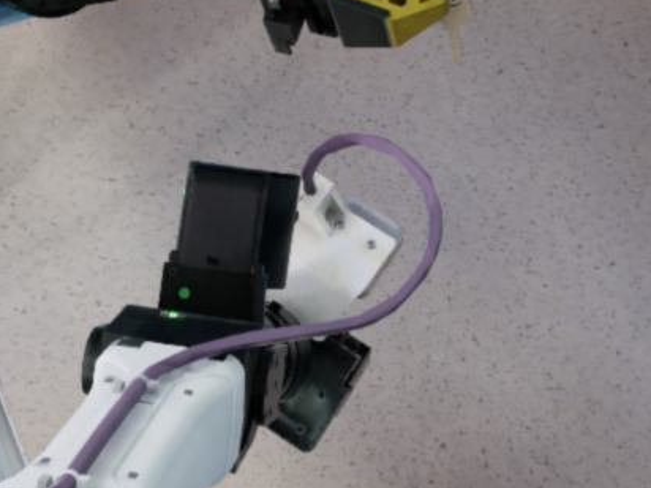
Prompt: The key seen at <457, 22> from the spot at pixel <417, 207>, distance, in metres? Return JSON.
Response: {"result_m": 0.3}

Prompt: Determine whether the spot at pixel <604, 35> is positioned at a distance of less than 3m from the camera. Return JSON.
Response: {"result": true}

Prompt: Give me the depth of the key seen at <457, 22>. Answer in metres. Return JSON.
Response: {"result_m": 1.0}

Prompt: What's the distance from my viewpoint to the spot at pixel <41, 376>, in metres? Return JSON.
Response: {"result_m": 1.2}

Prompt: Depth reading at the spot at pixel <21, 242>, in metres? Return JSON.
Response: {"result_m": 1.3}

Prompt: Is the spot at pixel <228, 485> nearer to the camera than the spot at pixel <422, 81>, or the other way round? Return JSON.
Response: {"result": "spot at pixel <228, 485>"}

Prompt: Camera-to-spot at pixel <637, 79> range, in metres? Return JSON.
Response: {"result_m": 1.4}

